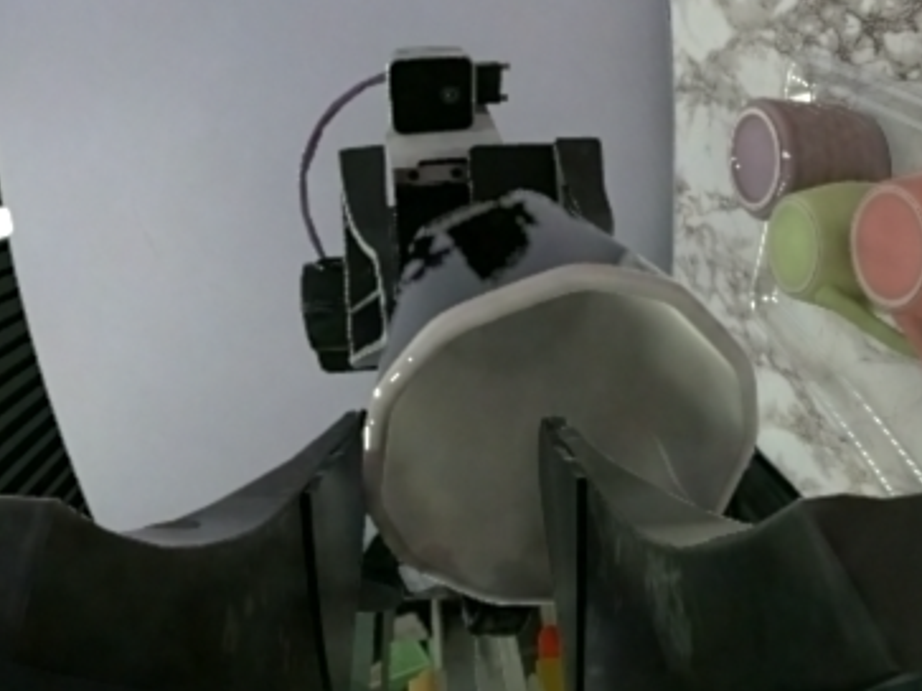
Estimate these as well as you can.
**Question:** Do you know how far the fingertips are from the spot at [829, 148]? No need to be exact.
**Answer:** The spot at [829, 148] lies roughly 0.32 m from the fingertips.

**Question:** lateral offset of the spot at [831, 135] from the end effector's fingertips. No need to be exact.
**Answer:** The horizontal offset in the image from the tool tip to the spot at [831, 135] is 0.23 m to the right.

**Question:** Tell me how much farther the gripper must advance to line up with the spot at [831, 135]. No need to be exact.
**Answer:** The forward distance from the fingertips along the approach axis to the spot at [831, 135] is 0.23 m.

